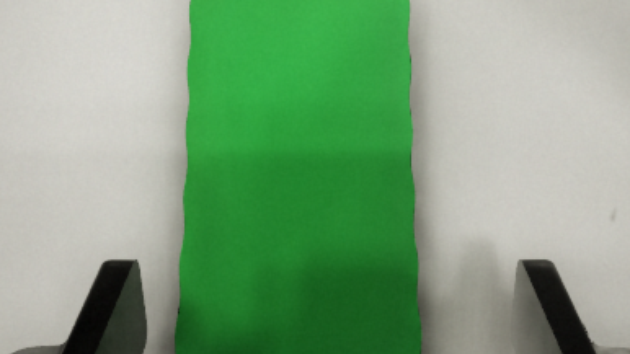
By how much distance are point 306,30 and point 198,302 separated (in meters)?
0.07

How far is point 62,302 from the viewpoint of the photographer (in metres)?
0.20

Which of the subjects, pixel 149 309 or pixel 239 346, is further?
pixel 149 309

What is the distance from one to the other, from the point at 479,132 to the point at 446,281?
0.04m

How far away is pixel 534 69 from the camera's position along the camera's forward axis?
209 millimetres

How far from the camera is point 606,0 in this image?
0.21 m

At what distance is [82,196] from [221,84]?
49 millimetres

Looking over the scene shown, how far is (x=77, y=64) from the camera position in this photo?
21.1 cm

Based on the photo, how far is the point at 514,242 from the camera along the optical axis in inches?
7.78

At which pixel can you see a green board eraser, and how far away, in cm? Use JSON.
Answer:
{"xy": [286, 136], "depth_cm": 18.5}

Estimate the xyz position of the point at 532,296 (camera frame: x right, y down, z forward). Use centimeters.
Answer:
(4.4, 2.4, 15.4)

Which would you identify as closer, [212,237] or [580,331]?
[580,331]

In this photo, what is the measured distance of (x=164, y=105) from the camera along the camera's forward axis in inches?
8.17

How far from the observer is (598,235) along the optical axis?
198 mm

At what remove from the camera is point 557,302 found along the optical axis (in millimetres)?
149

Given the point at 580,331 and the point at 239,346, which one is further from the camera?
the point at 239,346

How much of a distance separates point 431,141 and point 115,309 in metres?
0.10

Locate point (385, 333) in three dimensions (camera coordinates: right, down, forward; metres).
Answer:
(0.016, 0.036, 0.174)
